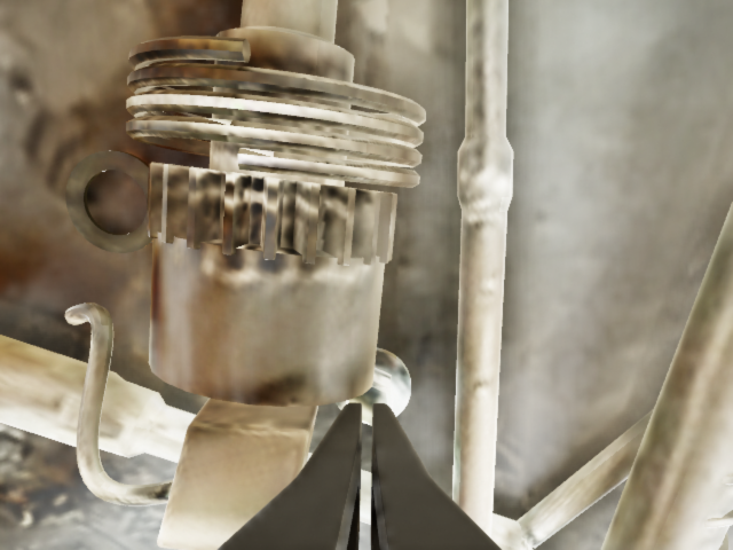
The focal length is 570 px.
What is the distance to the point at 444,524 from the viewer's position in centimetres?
6.8

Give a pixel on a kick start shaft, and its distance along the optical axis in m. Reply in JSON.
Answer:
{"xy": [274, 317], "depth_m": 0.082}

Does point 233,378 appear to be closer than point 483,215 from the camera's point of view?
Yes

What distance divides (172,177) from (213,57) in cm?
1.8

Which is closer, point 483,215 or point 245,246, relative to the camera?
point 245,246

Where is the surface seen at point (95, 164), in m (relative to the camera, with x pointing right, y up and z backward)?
(-0.057, 0.023, -0.121)

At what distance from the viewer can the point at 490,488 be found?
0.381 ft

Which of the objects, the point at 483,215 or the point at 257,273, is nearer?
the point at 257,273

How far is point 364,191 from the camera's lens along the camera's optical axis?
8.7 cm

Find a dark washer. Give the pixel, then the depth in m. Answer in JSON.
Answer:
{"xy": [94, 166], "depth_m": 0.121}

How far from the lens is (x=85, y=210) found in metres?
0.124

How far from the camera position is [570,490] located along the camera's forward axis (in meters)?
0.127

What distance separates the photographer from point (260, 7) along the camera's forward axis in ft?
0.286

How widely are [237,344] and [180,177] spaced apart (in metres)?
0.026

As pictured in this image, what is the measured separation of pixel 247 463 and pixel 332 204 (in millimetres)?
40

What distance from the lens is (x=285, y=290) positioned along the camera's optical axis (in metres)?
0.082

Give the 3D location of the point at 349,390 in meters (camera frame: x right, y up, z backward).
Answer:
(-0.003, -0.018, -0.091)

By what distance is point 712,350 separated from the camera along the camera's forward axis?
9.6 centimetres
